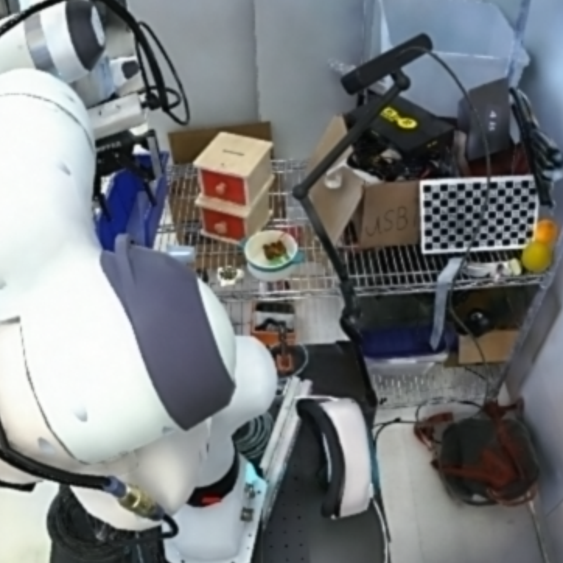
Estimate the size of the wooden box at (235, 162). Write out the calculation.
Actual size ≈ 18.5 cm
Endpoints: (226, 205), (241, 135)
Apparent size = √((241 − 226)² + (205 − 135)²) = 72 px
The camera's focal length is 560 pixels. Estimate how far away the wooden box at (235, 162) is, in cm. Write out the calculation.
Depth = focal length × actual size / apparent size = 560 × 18.5 / 72 = 143.9 cm
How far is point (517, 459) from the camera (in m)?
1.485
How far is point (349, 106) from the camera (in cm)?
227.9
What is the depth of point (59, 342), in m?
0.264
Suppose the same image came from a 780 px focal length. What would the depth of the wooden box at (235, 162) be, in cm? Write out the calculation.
Depth = focal length × actual size / apparent size = 780 × 18.5 / 72 = 200.4 cm
